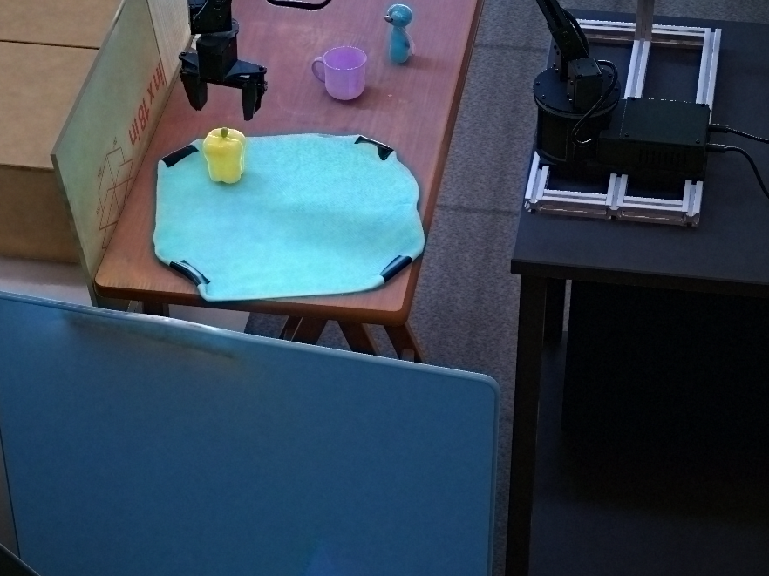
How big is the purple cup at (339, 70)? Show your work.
Real span ≈ 6.3 cm
Opposite edges: (339, 47), (339, 99)
Apparent span = 99 - 47 = 52 px
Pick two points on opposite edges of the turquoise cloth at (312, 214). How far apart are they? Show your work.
Real span ≈ 28.9 cm
Opposite edges: (155, 222), (416, 210)
Apparent span = √((416 - 155)² + (222 - 210)²) = 261 px
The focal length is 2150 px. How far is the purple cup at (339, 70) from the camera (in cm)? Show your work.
Distance = focal length · real span / apparent span = 2150 · 6.3 / 52 = 260.5 cm
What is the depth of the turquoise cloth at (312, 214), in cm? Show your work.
Distance = focal length · real span / apparent span = 2150 · 28.9 / 261 = 238.1 cm
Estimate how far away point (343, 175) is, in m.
2.438
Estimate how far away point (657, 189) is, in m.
2.444
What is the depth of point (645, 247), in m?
2.362
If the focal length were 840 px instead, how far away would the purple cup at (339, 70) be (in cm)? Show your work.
Distance = focal length · real span / apparent span = 840 · 6.3 / 52 = 101.8 cm
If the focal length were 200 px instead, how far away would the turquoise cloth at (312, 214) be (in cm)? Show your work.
Distance = focal length · real span / apparent span = 200 · 28.9 / 261 = 22.1 cm
